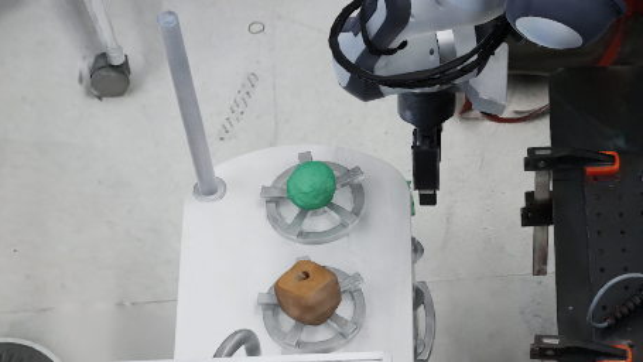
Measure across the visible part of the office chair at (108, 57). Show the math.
Physical size ≈ 15.4 cm
Opposite edges: (105, 4), (111, 97)
Apparent size = √((111 − 105)² + (97 − 4)²) = 93 px
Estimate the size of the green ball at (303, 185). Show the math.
Physical size ≈ 6.5 cm
Opposite edges: (285, 185), (336, 185)
Apparent size = 336 − 285 = 51 px
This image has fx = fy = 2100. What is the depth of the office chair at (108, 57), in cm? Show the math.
Distance = focal length × physical size ÷ apparent size = 2100 × 15.4 ÷ 93 = 347.7 cm
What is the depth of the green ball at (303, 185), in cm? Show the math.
Distance = focal length × physical size ÷ apparent size = 2100 × 6.5 ÷ 51 = 267.6 cm
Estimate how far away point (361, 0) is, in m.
2.35
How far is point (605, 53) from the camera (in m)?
3.36
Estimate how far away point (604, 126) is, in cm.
247.2
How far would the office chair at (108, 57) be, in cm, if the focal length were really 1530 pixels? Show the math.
Distance = focal length × physical size ÷ apparent size = 1530 × 15.4 ÷ 93 = 253.4 cm
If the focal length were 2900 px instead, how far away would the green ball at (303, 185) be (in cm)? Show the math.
Distance = focal length × physical size ÷ apparent size = 2900 × 6.5 ÷ 51 = 369.6 cm
